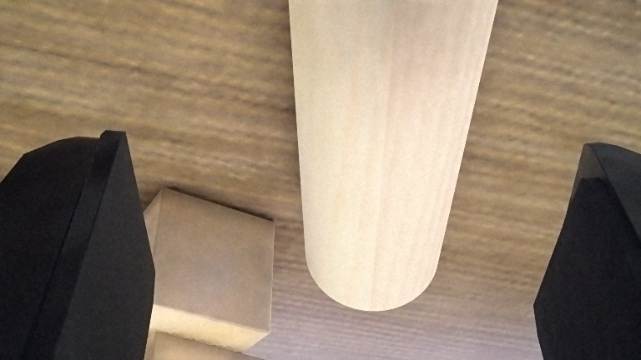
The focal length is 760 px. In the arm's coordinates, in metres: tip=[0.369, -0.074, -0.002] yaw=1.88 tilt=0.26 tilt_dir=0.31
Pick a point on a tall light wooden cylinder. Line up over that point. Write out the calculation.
Tall light wooden cylinder: at (396, 137)
Where the gripper would land: (343, 65)
Gap right in the picture ≈ 0.008 m
Gap up in the picture ≈ -0.014 m
Picture right, in the arm's axes = (cos(yaw), sin(yaw)) = (cos(1.88), sin(1.88)) = (-0.304, 0.953)
Picture up, in the arm's axes = (-sin(yaw), cos(yaw)) = (-0.953, -0.304)
Move = gap right × picture right + gap up × picture up = 0.008 × (-0.304, 0.953) + (-0.014) × (-0.953, -0.304) = (0.011, 0.012) m
New position = tip + move = (0.369, -0.074) + (0.011, 0.012) = (0.380, -0.062) m
Length of the move = √(0.011² + 0.012²) = 0.016 m
Lined up already (within 0.02 m)? 0.016 < 0.02, so yes
